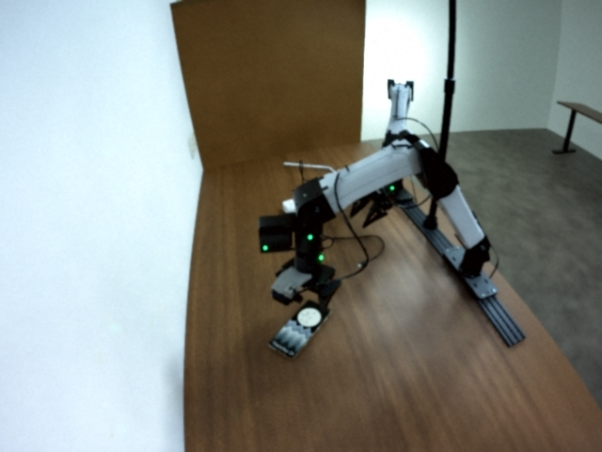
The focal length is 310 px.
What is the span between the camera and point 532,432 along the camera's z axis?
41.0cm

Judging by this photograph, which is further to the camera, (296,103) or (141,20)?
(296,103)

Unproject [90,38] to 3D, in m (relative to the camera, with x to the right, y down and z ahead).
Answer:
(-0.366, -0.327, 0.387)

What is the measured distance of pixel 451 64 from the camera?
25.90 inches

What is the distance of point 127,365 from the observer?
39.2 cm

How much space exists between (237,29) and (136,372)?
1322 mm

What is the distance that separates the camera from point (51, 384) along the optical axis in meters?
0.215

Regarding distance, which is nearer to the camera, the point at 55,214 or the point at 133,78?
the point at 55,214

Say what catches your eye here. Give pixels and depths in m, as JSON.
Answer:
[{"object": "phone", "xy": [285, 342], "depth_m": 0.677}]

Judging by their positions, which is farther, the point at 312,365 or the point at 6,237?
the point at 312,365

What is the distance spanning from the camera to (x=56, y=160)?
305mm

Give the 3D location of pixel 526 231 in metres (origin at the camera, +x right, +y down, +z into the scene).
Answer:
(1.794, 0.041, 2.034)

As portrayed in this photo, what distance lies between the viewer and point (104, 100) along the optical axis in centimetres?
45.7

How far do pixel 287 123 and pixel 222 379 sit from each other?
1198 millimetres

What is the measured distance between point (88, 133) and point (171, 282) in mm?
428

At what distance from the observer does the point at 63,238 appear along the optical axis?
0.305 m

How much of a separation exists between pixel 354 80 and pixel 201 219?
0.974 m

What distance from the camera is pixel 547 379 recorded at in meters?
0.492
